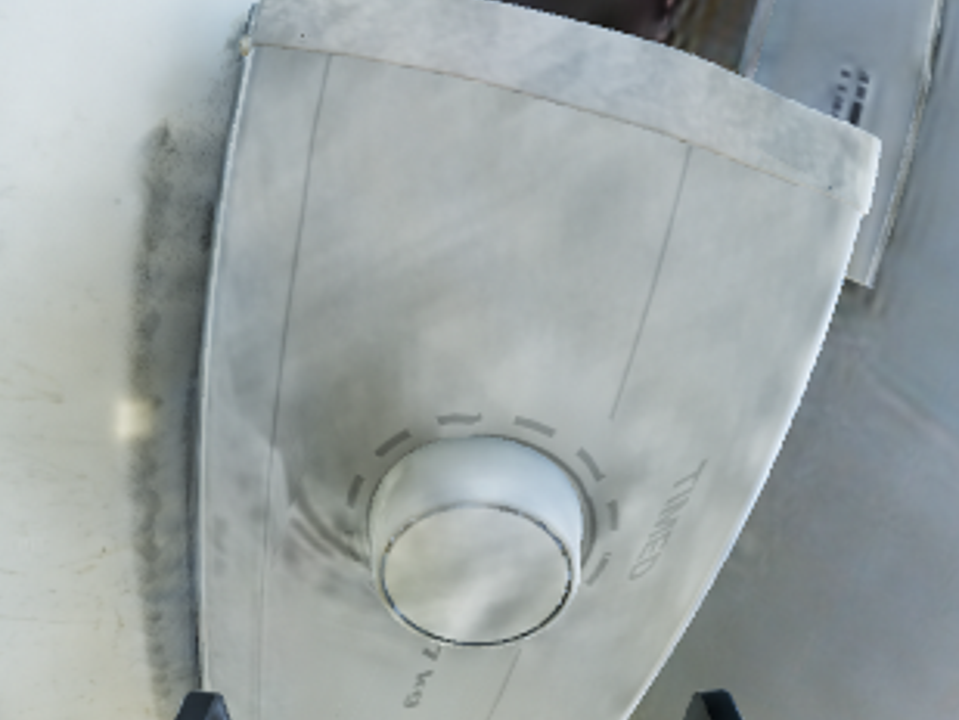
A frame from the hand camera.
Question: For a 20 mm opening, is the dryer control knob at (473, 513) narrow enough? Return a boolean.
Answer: False

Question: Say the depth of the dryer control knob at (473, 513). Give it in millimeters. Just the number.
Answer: 141

